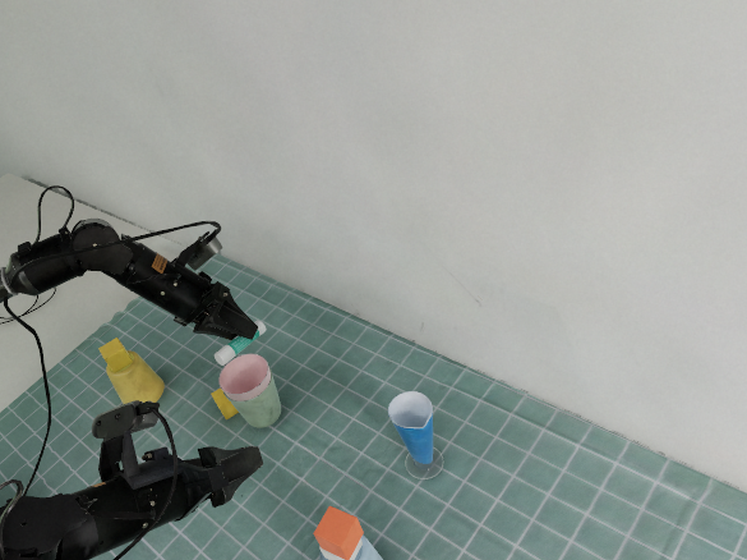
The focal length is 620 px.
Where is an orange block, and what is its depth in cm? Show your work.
Pixel: (345, 526)
Opposite edges: (319, 522), (358, 542)
Size in pixels = sqrt((358 - 319)^2 + (542 - 522)^2) = 44 px
Actual size: about 4.8 cm
Depth = focal length * actual size / size in pixels = 620 * 4.8 / 44 = 67.6 cm
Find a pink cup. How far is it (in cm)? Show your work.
Pixel: (233, 376)
Opposite edges: (224, 392), (266, 361)
Size in pixels = sqrt((266 - 224)^2 + (392 - 361)^2) = 52 px
Actual size: about 7.8 cm
Depth = focal length * actual size / size in pixels = 620 * 7.8 / 52 = 93.0 cm
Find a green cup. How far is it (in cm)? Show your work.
Pixel: (259, 413)
Opposite edges: (240, 412), (276, 393)
Size in pixels = sqrt((276 - 240)^2 + (412 - 393)^2) = 41 px
Actual size: about 6.1 cm
Depth = focal length * actual size / size in pixels = 620 * 6.1 / 41 = 92.2 cm
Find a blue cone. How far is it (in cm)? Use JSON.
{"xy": [428, 460], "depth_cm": 81.7}
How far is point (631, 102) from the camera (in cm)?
50.9
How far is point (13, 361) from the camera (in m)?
1.301
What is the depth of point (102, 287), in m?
1.409
